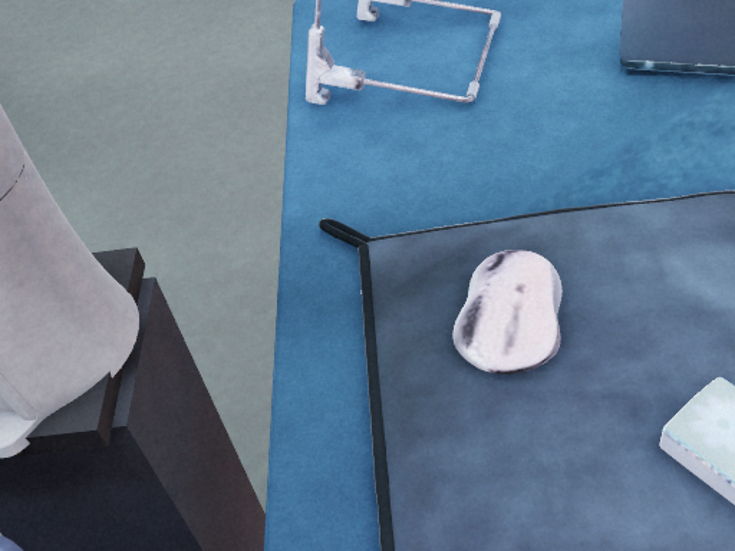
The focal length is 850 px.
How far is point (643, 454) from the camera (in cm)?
48.0
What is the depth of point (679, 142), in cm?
66.3
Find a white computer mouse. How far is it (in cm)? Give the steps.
Location: (526, 290)
Edge pixels: (460, 310), (556, 313)
Span in pixels = sqrt((556 - 460)**2 + (313 - 310)**2) = 96 px
Physical span ~ 6.0 cm
Depth = focal length * physical span / span in pixels = 850 * 6.0 / 96 = 53.1 cm
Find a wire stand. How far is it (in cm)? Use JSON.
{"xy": [316, 53], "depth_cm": 71.6}
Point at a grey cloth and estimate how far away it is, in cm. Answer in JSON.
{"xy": [665, 300], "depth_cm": 55.2}
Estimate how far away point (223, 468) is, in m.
0.767
